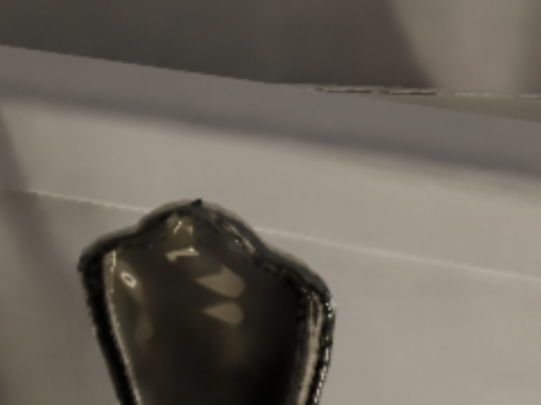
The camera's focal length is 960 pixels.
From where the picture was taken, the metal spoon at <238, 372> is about 9.6 cm away.
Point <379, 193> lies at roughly 16.5 cm from the camera.
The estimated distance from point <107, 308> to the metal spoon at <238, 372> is 1.5 cm.
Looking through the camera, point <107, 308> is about 9.8 cm away.
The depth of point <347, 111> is 17.0 cm.
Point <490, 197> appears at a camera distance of 16.0 cm.
